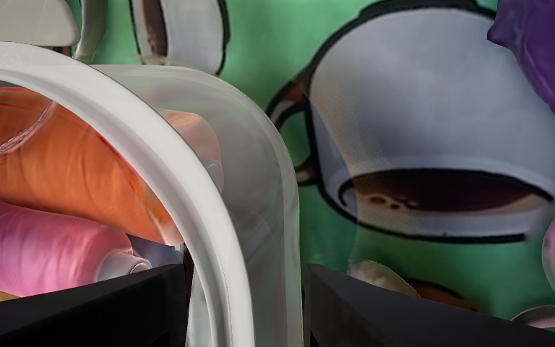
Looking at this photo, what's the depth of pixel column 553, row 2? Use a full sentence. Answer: The distance between the lens and pixel column 553, row 2 is 108 mm.
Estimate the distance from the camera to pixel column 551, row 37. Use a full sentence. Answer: Pixel column 551, row 37 lies at roughly 110 mm from the camera.
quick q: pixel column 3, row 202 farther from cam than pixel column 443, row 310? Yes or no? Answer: Yes.
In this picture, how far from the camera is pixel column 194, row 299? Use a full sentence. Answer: The depth at pixel column 194, row 299 is 113 mm.
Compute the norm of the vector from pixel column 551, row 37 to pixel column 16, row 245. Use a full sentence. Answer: The distance separating pixel column 551, row 37 and pixel column 16, row 245 is roughly 126 mm.
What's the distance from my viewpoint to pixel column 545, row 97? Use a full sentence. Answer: The depth of pixel column 545, row 97 is 113 mm.
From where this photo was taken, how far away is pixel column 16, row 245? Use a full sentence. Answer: In camera coordinates, pixel column 16, row 245 has a depth of 101 mm.
